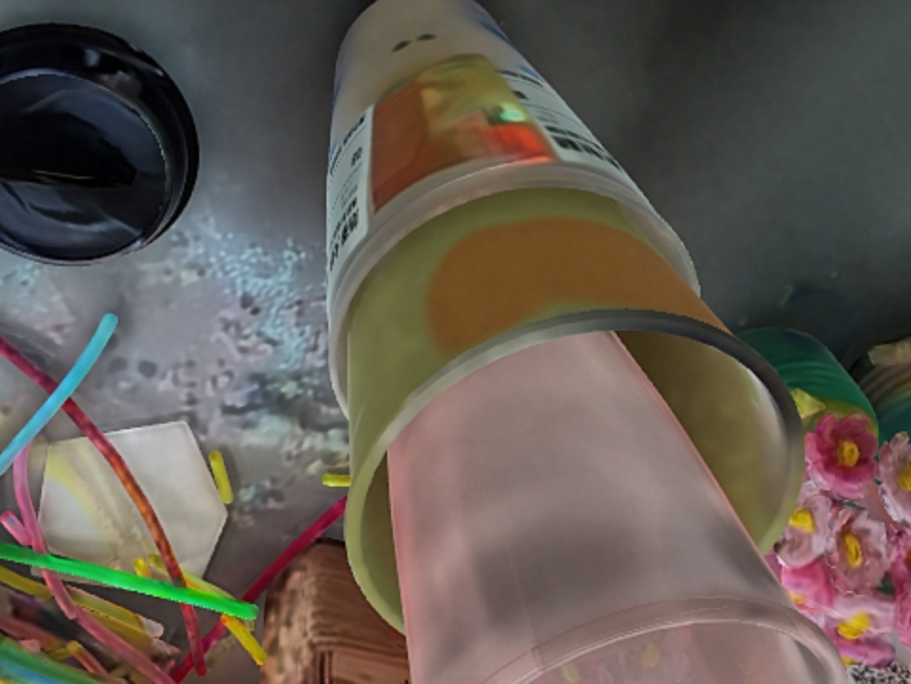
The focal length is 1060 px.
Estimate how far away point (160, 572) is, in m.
0.483
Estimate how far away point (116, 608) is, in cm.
49.3
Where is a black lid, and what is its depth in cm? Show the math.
Pixel: (97, 162)
Opposite edges: (62, 22), (62, 265)
Span in pixels = 265 - 22 = 243 px
Physical span ≈ 8.2 cm
Distance from the camera = focal length * physical span / span in pixels = 1060 * 8.2 / 243 = 35.8 cm
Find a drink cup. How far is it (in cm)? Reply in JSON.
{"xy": [407, 133], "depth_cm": 24.7}
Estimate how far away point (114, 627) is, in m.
0.487
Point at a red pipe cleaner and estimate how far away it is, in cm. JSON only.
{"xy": [317, 523], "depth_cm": 47.7}
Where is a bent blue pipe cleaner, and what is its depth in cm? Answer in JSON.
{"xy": [65, 390], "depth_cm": 40.3}
